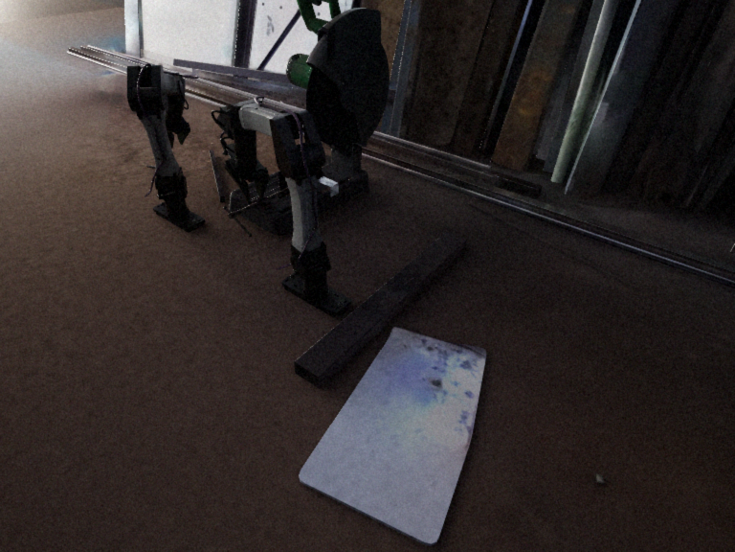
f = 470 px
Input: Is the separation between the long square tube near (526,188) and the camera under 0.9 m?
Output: nope
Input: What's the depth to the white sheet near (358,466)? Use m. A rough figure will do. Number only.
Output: 0.9
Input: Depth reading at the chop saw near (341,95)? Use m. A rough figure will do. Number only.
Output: 1.4
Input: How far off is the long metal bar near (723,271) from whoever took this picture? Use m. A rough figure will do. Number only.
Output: 1.3
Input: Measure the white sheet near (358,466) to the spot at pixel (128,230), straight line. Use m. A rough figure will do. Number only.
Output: 1.1
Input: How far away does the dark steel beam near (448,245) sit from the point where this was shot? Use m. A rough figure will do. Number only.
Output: 1.4
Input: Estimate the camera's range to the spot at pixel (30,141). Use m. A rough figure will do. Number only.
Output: 2.0
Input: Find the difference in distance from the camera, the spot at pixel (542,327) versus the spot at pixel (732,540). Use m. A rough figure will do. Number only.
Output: 0.4
